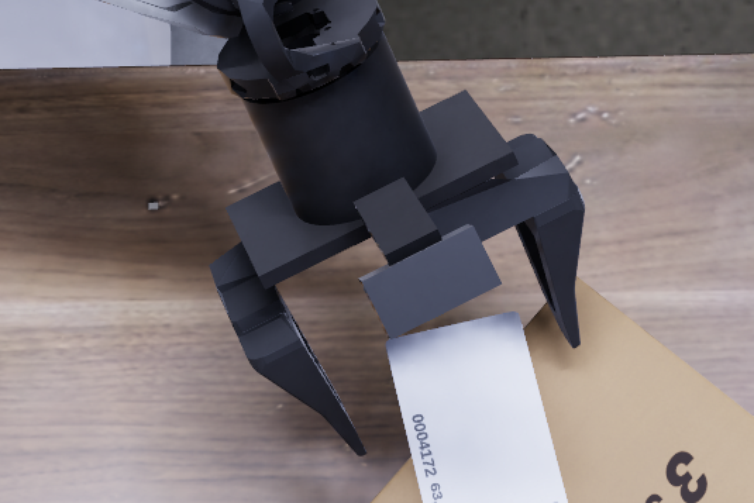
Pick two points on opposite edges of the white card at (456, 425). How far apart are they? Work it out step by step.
Actual size ≈ 5.4 cm
Opposite edges: (407, 437), (542, 405)
Apparent size = √((542 - 407)² + (437 - 405)²) = 139 px
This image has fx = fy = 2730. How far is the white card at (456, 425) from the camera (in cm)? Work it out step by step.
Depth = focal length · actual size / apparent size = 2730 · 5.4 / 139 = 106.1 cm
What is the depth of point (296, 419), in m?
1.155
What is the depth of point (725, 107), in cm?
119.3
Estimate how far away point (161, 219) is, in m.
1.188
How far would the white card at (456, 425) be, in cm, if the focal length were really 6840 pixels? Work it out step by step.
Depth = focal length · actual size / apparent size = 6840 · 5.4 / 139 = 265.7 cm
